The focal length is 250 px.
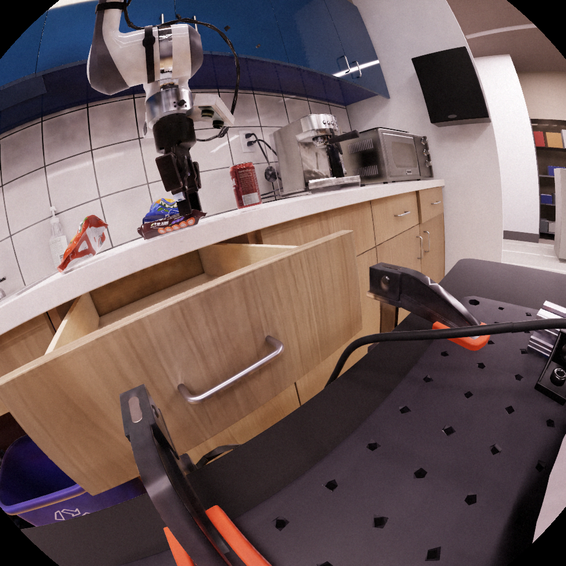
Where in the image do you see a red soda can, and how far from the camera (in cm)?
[251, 192], 50.5 cm

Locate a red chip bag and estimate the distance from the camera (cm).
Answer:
[93,241], 31.8 cm

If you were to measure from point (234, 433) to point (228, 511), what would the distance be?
1.758ft

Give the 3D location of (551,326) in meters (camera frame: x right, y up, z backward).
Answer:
(0.120, -0.020, -0.063)

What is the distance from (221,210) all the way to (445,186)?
1.288 meters

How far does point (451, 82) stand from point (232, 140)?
1189 millimetres

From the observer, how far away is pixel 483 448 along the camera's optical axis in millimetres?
63

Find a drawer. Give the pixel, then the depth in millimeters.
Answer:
[434, 202], 1107 millimeters

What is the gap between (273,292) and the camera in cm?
24.9

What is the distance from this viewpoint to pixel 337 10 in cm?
80.3

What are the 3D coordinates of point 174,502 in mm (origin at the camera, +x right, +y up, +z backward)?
(-35, -71, -53)

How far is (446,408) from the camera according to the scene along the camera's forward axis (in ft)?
0.296

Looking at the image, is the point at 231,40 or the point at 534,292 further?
the point at 231,40

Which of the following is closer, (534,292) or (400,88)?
(534,292)

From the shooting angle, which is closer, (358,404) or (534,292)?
(358,404)

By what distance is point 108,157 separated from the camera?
701 mm

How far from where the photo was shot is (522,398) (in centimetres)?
7.3

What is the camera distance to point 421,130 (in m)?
1.155

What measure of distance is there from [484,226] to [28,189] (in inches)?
86.18

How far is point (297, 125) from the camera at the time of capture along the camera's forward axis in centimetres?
79.1
